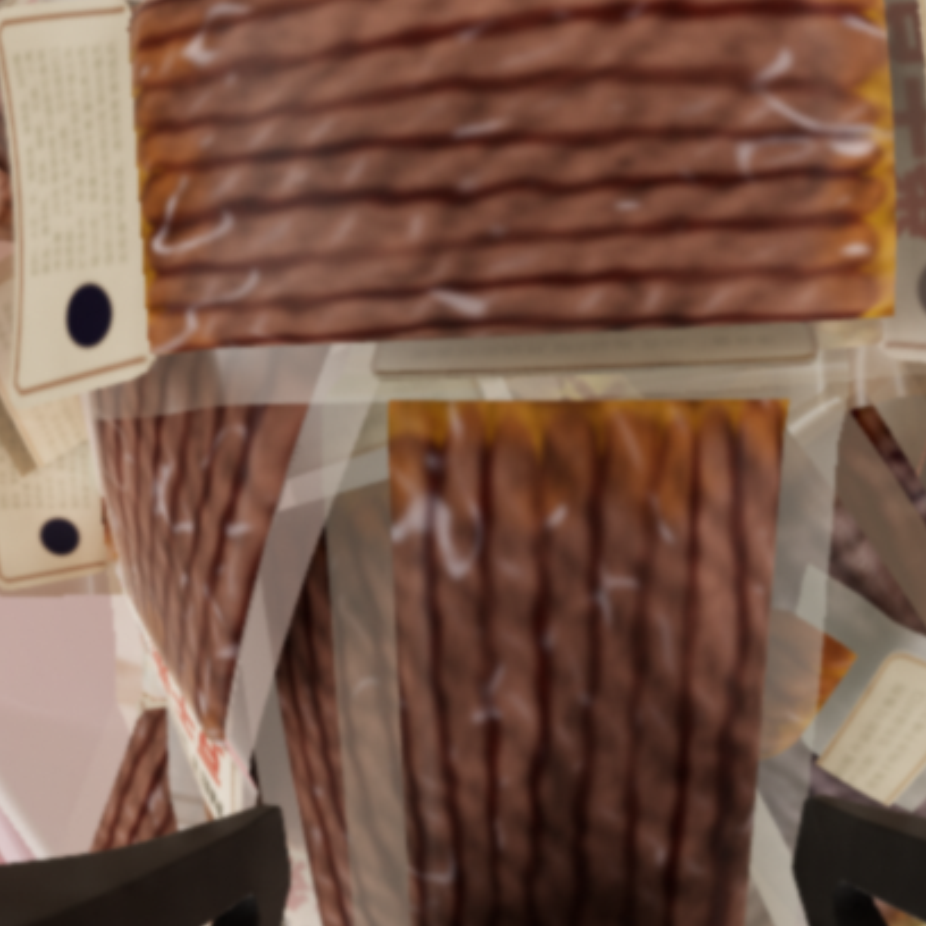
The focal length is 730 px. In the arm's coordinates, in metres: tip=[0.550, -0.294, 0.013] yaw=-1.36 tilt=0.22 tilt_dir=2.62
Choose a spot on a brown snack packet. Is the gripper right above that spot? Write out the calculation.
Brown snack packet: at (541, 593)
Spot straight below the gripper: (550, 830)
Gap right in the picture ~ -0.002 m
Gap up in the picture ~ 0.036 m
Picture right, in the arm's axes = (cos(yaw), sin(yaw)) = (cos(-1.36), sin(-1.36)) = (0.209, -0.978)
Picture up, in the arm's axes = (-sin(yaw), cos(yaw)) = (0.978, 0.209)
Move = gap right * picture right + gap up * picture up = -0.002 * (0.209, -0.978) + 0.036 * (0.978, 0.209) = (0.035, 0.009) m
Goal = tip + move = (0.550, -0.294) + (0.035, 0.009) = (0.585, -0.285) m
Length of the move = sqrt(0.035**2 + 0.009**2) = 0.036 m
Lined up (within 0.02 m)? 0.036 >= 0.02, so no
